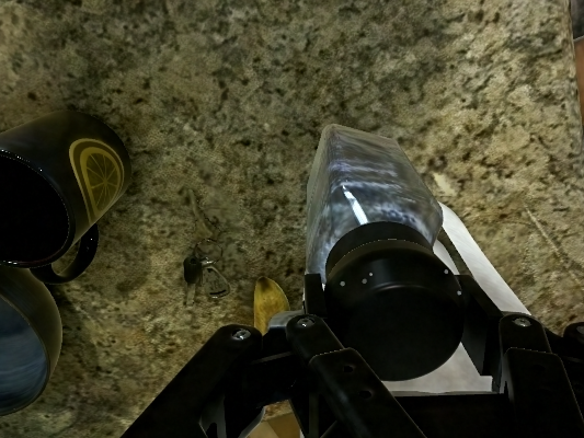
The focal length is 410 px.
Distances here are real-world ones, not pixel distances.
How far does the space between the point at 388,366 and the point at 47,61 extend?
1.056 ft

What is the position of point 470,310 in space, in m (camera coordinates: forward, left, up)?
(0.143, -0.064, -0.032)

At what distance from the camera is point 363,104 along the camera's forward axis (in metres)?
0.32

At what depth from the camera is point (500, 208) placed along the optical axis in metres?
0.36

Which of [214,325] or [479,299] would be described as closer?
[479,299]

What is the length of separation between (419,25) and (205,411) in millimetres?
293

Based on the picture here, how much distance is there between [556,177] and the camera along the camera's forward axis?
1.121 ft

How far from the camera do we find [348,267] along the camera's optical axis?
0.14 m

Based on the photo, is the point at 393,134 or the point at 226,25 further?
the point at 393,134

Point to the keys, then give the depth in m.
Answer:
(212, 287), 0.402 m

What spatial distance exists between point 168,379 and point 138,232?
187mm

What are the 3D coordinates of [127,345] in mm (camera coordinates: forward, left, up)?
(443, 173, -134)

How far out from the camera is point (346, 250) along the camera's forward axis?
160mm

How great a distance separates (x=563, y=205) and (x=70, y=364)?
519 mm

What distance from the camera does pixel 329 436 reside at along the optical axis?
0.277ft

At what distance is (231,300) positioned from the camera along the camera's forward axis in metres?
0.41

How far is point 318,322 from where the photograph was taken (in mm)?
121

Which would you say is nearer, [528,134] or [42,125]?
[42,125]
